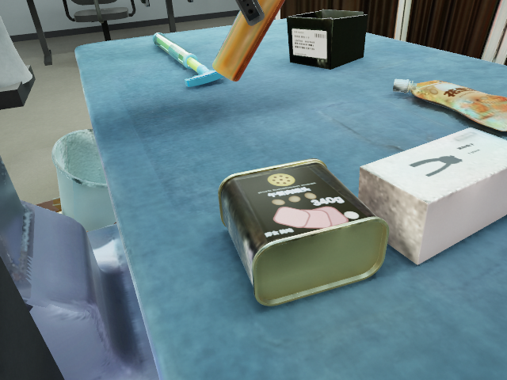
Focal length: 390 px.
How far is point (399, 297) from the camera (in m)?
0.256
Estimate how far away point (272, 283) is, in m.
0.248
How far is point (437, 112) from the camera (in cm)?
52.3
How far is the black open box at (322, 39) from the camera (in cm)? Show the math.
Actual size ≈ 15.1 cm
Edge pixels: (288, 39), (365, 39)
Size in the image = 365 − 288 = 77 px
Distance = focal length × actual size / size in the image = 390 × 15.1 / 77 = 76.5 cm
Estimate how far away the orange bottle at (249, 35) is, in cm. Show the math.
Actual size ≈ 4.0 cm
Edge pixels: (232, 25), (260, 42)
Size in the image = √((260 − 232)² + (42 − 25)²) = 33 px
Distance = focal length × actual size / size in the image = 390 × 4.0 / 33 = 47.3 cm
